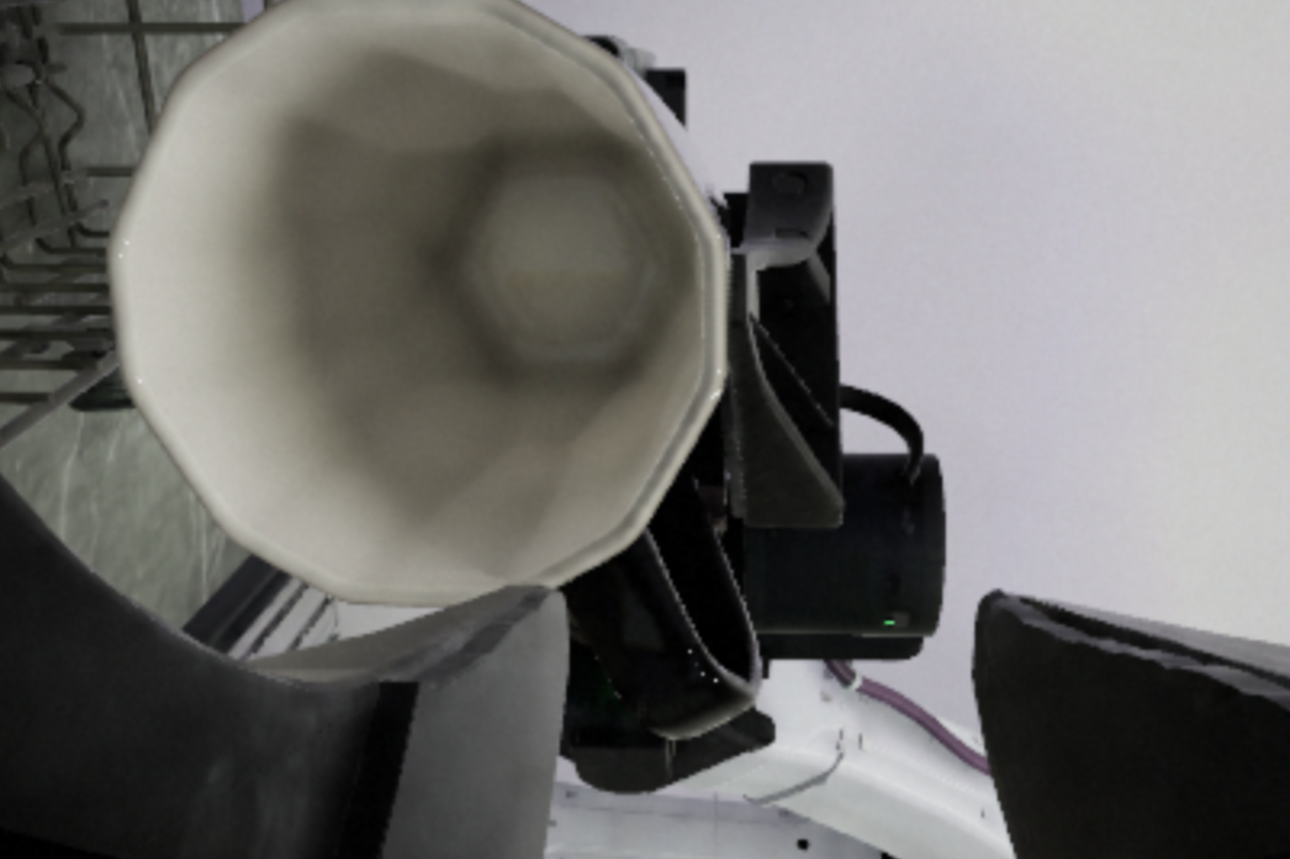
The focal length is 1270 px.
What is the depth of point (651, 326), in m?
0.271
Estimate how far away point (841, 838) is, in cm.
59.8
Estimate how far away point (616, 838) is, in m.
0.587
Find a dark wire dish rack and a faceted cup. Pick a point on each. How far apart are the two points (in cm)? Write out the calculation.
Dark wire dish rack: pixel (98, 336), depth ~ 40.1 cm
Faceted cup: pixel (390, 242), depth ~ 25.5 cm
Difference in the image plane ~ 12.6 cm
Depth difference = 40.1 - 25.5 = 14.6 cm
Total distance = sqrt(difference in the image plane**2 + depth difference**2) = sqrt(12.6**2 + 14.6**2) = 19.3 cm
